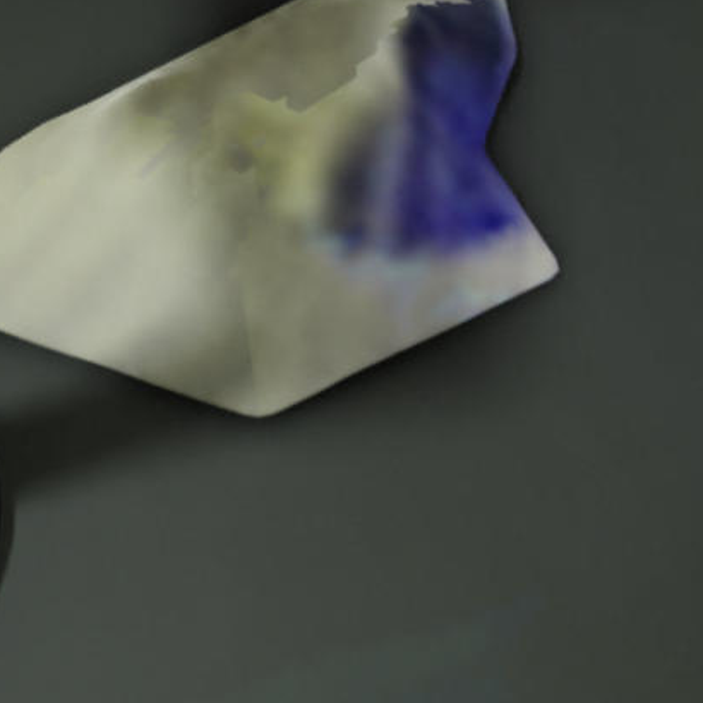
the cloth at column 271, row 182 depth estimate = 0.324 m
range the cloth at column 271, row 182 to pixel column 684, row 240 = 0.122 m
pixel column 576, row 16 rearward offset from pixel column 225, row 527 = 0.056 m
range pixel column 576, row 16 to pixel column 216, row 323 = 0.154 m
